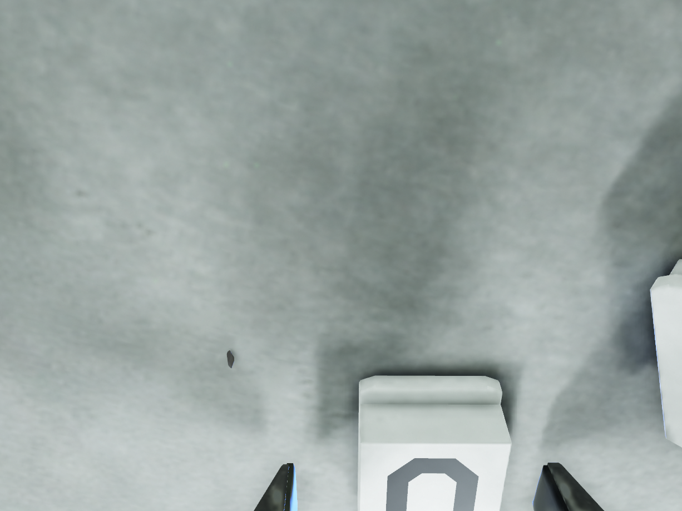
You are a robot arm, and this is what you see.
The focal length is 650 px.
(1) How far does the camera sit from the spot at pixel (138, 489)?
A. 0.06 m
B. 0.12 m
Solution: B
(2) How far does the camera sit from the spot at pixel (480, 164)?
A. 0.25 m
B. 0.15 m
C. 0.43 m
D. 0.08 m
Solution: D
(3) How far does the camera sit from the spot at pixel (327, 491)?
A. 0.12 m
B. 0.08 m
Solution: A
(4) How far does the camera sit from the spot at pixel (256, 491)?
A. 0.12 m
B. 0.24 m
Solution: A
(5) How far does the camera sit from the spot at pixel (166, 94)?
A. 0.25 m
B. 0.05 m
C. 0.14 m
D. 0.08 m
Solution: D
(6) How far does the camera sit from the spot at pixel (131, 443)?
A. 0.03 m
B. 0.22 m
C. 0.05 m
D. 0.11 m
Solution: D
